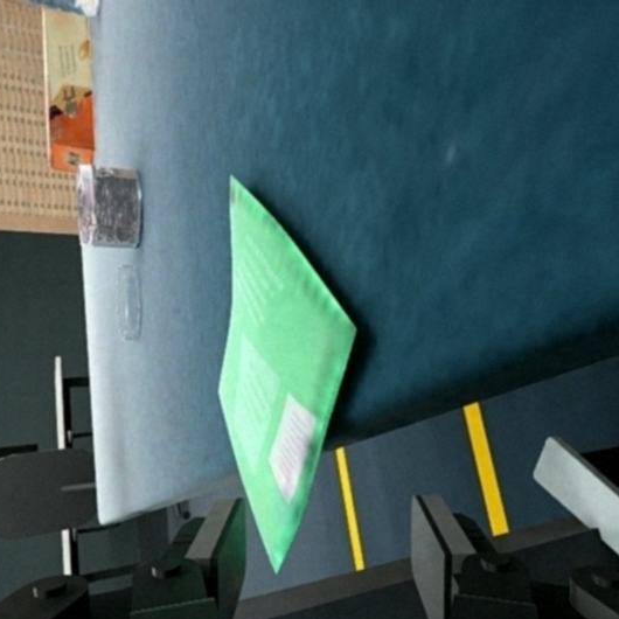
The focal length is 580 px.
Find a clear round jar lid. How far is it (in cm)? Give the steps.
Location: (129, 298)
Edges: (128, 265), (128, 339)
Apparent size = 339 - 265 = 74 px
Actual size ≈ 5.9 cm
Distance from the camera = focal length · actual size / apparent size = 580 · 5.9 / 74 = 46.2 cm
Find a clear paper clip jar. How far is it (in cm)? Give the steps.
Location: (119, 187)
Edges: (110, 165), (110, 247)
Apparent size = 247 - 165 = 82 px
Actual size ≈ 5.8 cm
Distance from the camera = focal length · actual size / apparent size = 580 · 5.8 / 82 = 41.0 cm
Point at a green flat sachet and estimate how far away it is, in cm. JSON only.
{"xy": [293, 371], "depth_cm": 15.6}
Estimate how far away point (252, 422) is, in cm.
19.2
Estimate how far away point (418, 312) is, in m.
0.12
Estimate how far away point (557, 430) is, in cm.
102.4
